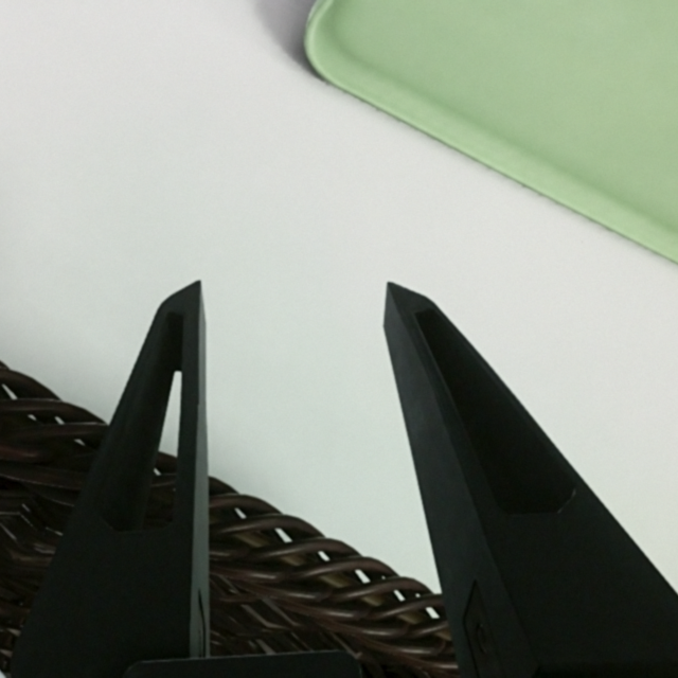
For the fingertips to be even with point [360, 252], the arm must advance 159 mm.
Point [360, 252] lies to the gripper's right.
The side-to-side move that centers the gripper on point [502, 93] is 114 mm right.
